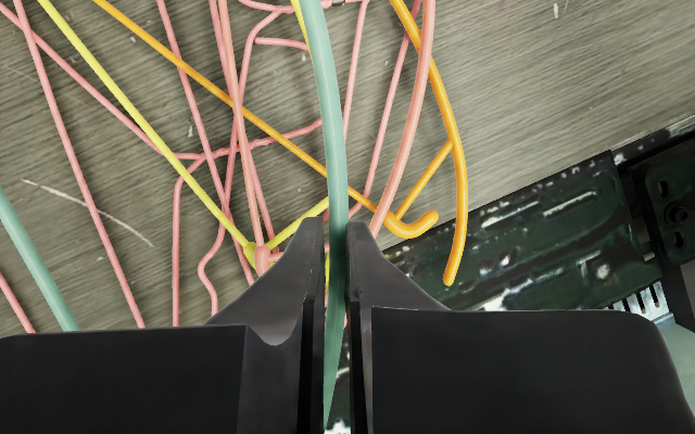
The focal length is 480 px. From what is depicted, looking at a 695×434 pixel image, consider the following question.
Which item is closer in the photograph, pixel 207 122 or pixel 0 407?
pixel 0 407

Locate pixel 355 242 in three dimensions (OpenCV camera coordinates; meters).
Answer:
(0.002, 0.007, 0.124)

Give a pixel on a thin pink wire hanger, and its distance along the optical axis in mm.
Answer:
(128, 297), 276 mm

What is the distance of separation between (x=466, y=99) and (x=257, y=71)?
0.13 m

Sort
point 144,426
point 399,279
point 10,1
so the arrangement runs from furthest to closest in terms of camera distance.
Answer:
1. point 10,1
2. point 399,279
3. point 144,426

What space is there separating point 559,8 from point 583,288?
7.22 inches

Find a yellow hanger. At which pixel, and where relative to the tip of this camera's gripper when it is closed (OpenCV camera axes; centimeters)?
(199,191), offset (-7.6, -1.2, 11.6)

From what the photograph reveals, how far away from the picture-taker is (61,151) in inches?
10.67

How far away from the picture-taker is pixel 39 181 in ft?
0.89

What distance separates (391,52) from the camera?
11.26 inches

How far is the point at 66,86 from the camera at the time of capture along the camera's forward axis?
26.6 cm

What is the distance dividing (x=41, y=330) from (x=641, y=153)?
396 mm

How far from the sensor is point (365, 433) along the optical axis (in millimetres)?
74

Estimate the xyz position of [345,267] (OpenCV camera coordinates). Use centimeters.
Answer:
(0.0, 1.5, 14.4)

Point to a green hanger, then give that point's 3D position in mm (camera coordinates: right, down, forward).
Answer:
(333, 301), at (-4, 25, 145)

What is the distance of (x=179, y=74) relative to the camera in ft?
0.85

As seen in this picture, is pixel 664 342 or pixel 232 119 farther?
pixel 232 119

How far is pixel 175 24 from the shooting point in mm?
268

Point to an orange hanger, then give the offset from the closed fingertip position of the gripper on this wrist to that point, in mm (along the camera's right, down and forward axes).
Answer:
(451, 130), offset (63, -47, 124)

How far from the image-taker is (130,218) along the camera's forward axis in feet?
0.93

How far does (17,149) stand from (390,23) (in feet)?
0.73
